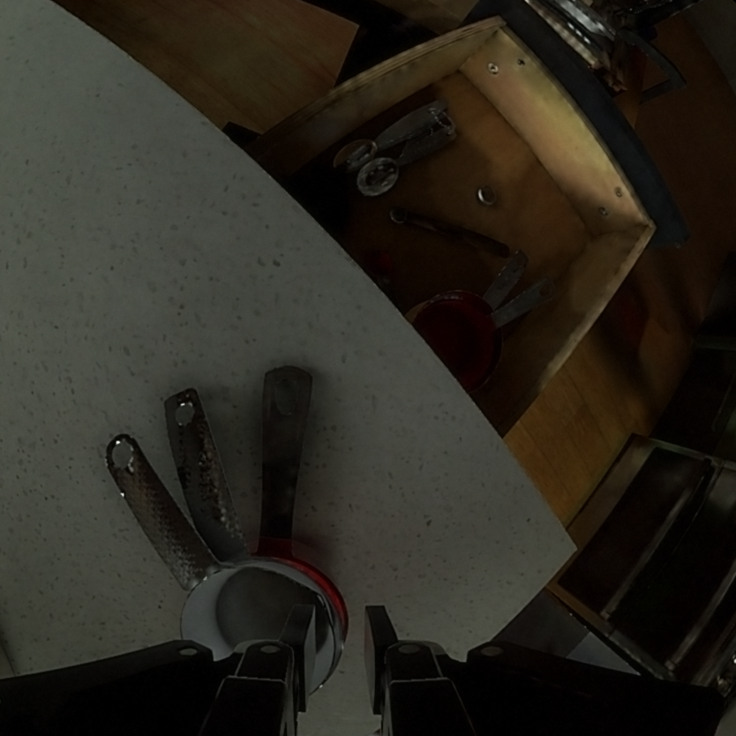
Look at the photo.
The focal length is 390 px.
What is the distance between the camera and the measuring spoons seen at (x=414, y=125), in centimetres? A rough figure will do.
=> Depth: 32 cm.
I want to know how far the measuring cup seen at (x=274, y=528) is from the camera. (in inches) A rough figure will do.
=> The camera is 5 in from the measuring cup seen at (x=274, y=528).
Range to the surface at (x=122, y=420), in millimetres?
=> Depth: 144 mm.
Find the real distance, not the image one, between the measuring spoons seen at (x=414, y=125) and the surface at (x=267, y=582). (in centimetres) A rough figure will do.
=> Roughly 37 cm in a straight line.
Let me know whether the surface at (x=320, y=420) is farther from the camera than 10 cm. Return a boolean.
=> true
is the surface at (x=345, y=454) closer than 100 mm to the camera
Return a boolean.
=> false
